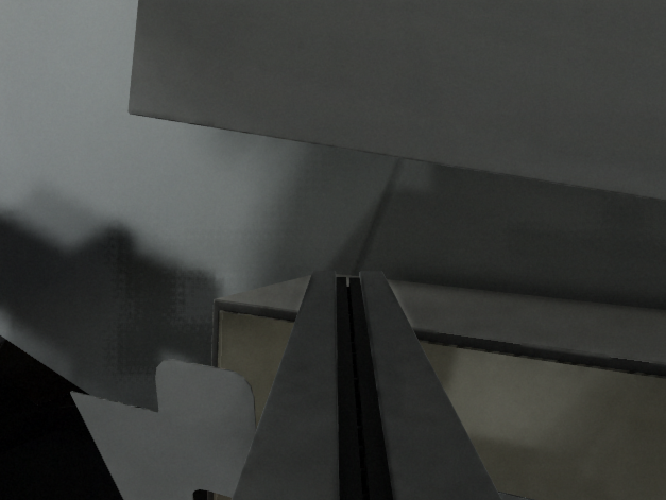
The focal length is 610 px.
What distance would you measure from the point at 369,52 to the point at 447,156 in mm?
28

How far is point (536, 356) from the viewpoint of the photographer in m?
0.156

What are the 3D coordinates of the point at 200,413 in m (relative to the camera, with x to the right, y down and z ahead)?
(-0.028, 0.035, 0.129)

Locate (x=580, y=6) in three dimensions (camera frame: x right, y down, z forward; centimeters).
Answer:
(4.5, -4.5, 11.1)

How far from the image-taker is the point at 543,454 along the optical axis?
236 mm

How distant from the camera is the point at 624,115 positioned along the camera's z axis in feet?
0.361

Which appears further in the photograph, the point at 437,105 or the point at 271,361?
the point at 271,361

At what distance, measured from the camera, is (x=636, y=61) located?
0.356ft

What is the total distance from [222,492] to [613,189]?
0.352ft

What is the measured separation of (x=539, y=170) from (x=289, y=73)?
0.059m

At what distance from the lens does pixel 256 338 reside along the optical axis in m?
0.222

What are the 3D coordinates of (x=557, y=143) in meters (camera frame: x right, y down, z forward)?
(0.043, -0.020, 0.115)

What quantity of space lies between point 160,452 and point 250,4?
0.106 metres

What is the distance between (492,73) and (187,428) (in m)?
0.098

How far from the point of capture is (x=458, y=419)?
0.202 feet

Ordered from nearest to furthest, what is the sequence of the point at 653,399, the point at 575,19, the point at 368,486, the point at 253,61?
the point at 368,486
the point at 575,19
the point at 253,61
the point at 653,399

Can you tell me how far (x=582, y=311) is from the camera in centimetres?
20.6

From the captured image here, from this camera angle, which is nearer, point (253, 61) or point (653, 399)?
point (253, 61)

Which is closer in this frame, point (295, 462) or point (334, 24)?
point (295, 462)

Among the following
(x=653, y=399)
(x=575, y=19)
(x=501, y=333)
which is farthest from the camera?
(x=653, y=399)

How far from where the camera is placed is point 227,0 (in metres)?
0.142

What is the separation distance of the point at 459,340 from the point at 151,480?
0.087 m

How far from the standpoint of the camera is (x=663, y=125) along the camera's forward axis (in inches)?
4.24
